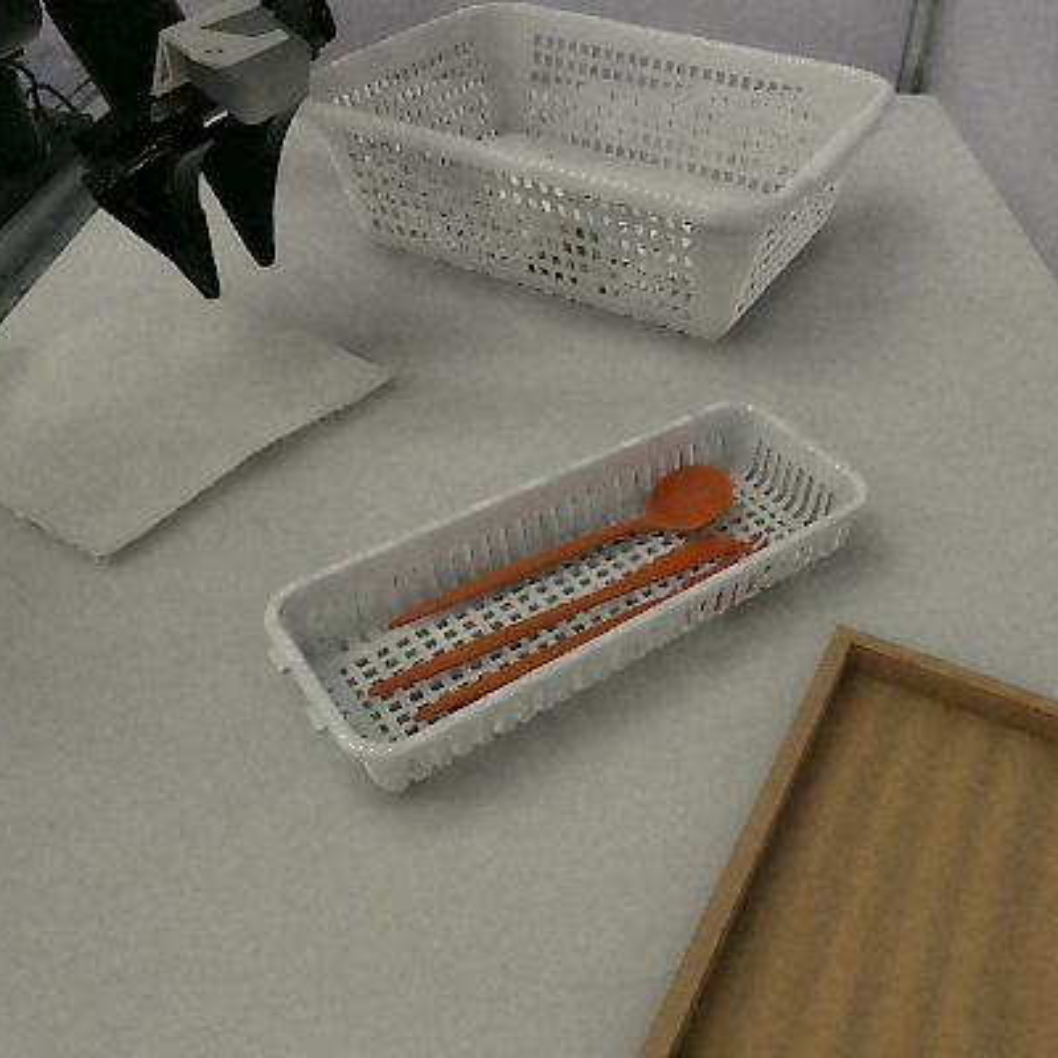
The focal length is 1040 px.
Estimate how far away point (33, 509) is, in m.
0.52
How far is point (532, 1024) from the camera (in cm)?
34.2
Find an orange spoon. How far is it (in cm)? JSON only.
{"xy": [686, 498], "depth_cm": 53.2}
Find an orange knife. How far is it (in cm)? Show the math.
Position in the image: (686, 554)
Endpoints: (367, 689), (730, 539)
Span in the image = sqrt((730 - 367)^2 + (689 - 539)^2) = 393 px
Real span ≈ 18.5 cm
Distance from the camera = focal length * real span / span in the image = 1040 * 18.5 / 393 = 49.0 cm
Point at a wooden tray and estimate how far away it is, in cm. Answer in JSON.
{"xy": [689, 995], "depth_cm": 32.6}
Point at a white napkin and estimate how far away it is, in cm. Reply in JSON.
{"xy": [70, 421], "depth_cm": 57.4}
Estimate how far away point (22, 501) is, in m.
0.52
